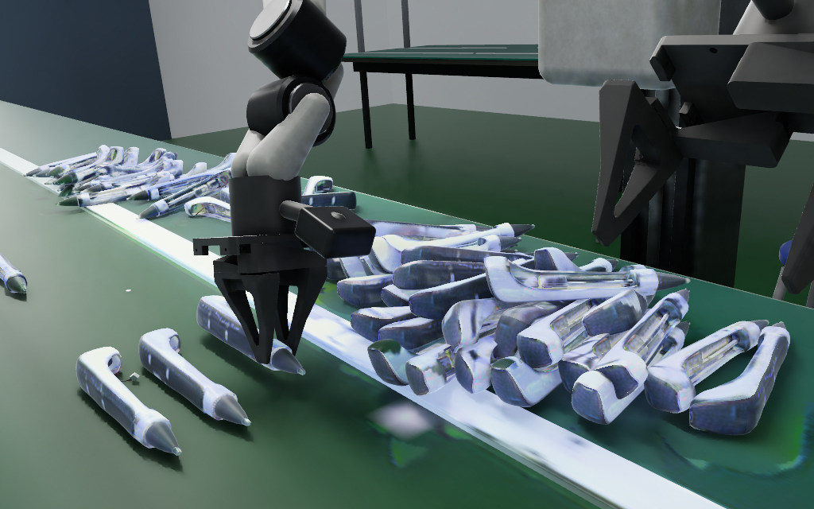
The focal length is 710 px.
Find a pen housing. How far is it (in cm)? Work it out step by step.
Location: (98, 200)
Edges: (70, 205), (170, 178)
Apparent size = √((170 − 70)² + (205 − 178)²) = 104 px
Real size ≈ 16.2 cm
Distance = focal length × real size / apparent size = 710 × 16.2 / 104 = 110.6 cm
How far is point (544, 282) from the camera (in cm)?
58.8
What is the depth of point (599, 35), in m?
0.687
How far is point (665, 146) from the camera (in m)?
0.375
